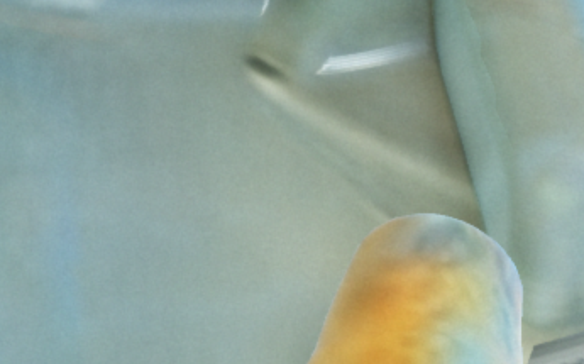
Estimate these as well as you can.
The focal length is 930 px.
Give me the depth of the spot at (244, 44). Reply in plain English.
From where the picture was taken, the spot at (244, 44) is about 17.8 centimetres away.
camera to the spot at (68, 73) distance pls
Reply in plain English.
Relative to the camera, the spot at (68, 73) sits at a depth of 16.7 centimetres.
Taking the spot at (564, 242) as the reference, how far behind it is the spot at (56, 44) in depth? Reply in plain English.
The depth gap between the spot at (564, 242) and the farther spot at (56, 44) is 4.7 centimetres.
